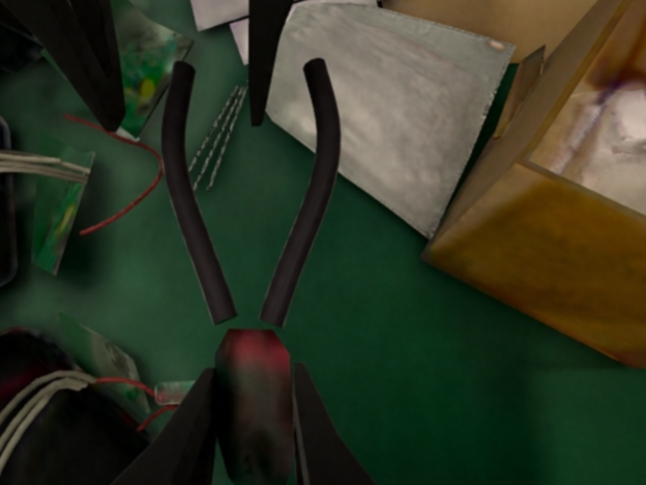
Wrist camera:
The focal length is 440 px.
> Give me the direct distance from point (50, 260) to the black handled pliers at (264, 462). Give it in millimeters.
184 millimeters
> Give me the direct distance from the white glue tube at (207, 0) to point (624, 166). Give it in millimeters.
299 millimeters
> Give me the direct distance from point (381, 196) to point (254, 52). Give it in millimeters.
199 millimeters
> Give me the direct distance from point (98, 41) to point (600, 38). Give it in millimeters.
177 millimeters
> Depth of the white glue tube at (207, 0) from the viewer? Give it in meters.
0.332 meters
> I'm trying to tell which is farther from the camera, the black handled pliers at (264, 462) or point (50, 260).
point (50, 260)
